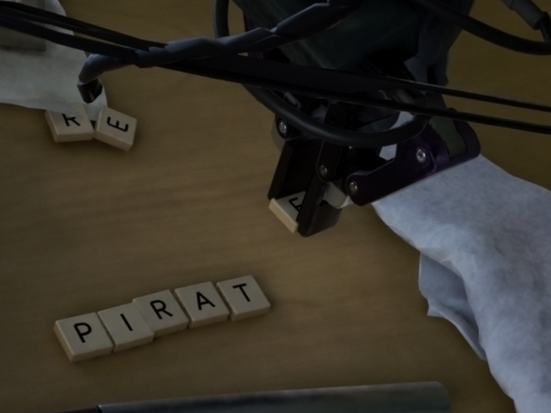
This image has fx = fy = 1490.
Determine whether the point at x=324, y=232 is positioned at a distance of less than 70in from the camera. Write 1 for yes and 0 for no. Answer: 1
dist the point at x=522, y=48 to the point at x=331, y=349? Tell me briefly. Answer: 8.6in
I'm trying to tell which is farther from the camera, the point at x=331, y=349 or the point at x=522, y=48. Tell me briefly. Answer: That's the point at x=331, y=349.
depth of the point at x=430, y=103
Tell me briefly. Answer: It's roughly 23.1in from the lens.
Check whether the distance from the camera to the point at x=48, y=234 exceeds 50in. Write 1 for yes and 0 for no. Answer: 0
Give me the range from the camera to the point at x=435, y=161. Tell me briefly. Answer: That's 22.8in.
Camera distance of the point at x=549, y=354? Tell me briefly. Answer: Maybe 26.1in.
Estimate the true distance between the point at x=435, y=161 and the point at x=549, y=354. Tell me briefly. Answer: Around 5.2in, point to point.
